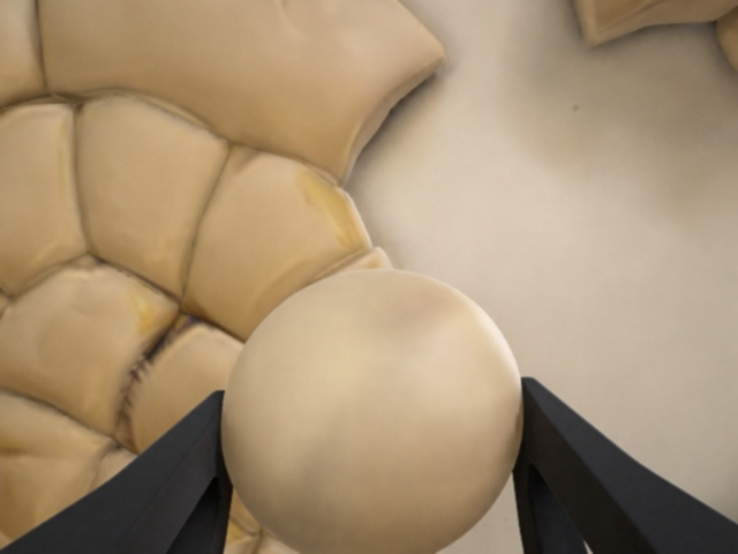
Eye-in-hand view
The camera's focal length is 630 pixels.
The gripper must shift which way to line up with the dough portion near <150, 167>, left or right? My answer: left.
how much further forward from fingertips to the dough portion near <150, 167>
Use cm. About 7.9 centimetres, forward only.
